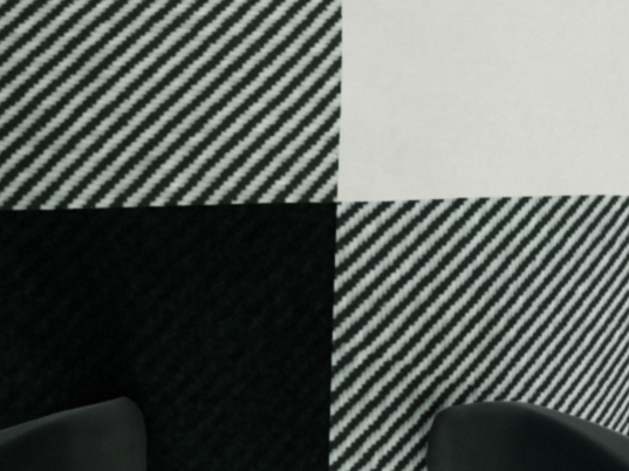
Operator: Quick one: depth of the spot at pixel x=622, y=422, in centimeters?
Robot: 12.5 cm
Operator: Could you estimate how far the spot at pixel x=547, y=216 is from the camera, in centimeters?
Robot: 10.9 cm
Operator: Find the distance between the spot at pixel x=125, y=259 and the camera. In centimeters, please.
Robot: 9.4 cm
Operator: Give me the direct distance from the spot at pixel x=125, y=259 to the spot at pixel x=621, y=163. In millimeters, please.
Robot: 105 mm
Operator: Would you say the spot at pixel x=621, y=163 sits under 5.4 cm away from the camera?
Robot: Nope
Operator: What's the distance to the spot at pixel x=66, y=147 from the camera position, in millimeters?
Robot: 95 mm
